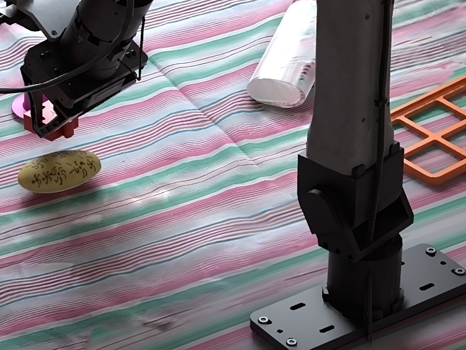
I'm curious how long the yellow egg-shaped container at [53, 176] is.
0.3 feet.

Guess how far the yellow egg-shaped container at [53, 176] is from the lens.
9.4 feet.

